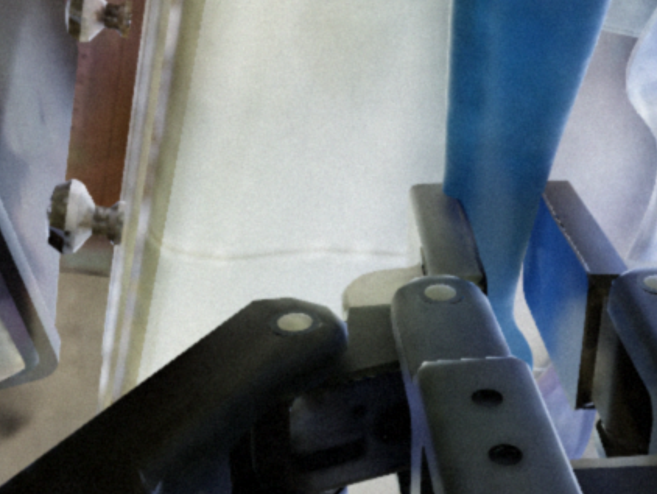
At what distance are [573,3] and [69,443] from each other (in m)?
0.083

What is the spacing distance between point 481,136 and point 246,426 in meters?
0.061

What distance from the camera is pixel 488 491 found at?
86 mm

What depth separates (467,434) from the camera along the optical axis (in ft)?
0.305

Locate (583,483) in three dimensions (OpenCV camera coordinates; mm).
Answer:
(24, 23, 98)

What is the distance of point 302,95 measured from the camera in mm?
166

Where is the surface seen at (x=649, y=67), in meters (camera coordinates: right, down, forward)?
(0.055, -0.031, 0.174)

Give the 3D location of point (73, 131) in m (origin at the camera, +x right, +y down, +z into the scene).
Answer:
(-0.346, -0.157, 1.424)

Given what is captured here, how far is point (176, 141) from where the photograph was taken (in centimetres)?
17.4

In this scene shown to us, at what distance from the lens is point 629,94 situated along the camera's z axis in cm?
17.8

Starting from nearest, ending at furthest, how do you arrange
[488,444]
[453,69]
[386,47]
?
[488,444] → [453,69] → [386,47]

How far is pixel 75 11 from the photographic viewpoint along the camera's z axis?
492 millimetres

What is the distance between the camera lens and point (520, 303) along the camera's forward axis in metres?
0.233

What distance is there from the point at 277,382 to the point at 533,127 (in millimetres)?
60

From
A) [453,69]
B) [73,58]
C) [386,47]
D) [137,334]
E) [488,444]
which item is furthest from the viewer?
[73,58]

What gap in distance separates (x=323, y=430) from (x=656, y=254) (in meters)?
0.104

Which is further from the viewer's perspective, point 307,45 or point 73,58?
point 73,58

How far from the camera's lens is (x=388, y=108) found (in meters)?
0.174

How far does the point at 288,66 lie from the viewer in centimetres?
16.0

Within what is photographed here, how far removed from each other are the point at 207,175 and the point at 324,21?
3.7cm

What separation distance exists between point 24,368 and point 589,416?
2.406 feet

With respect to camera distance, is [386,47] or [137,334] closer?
[386,47]

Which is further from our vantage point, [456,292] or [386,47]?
[386,47]
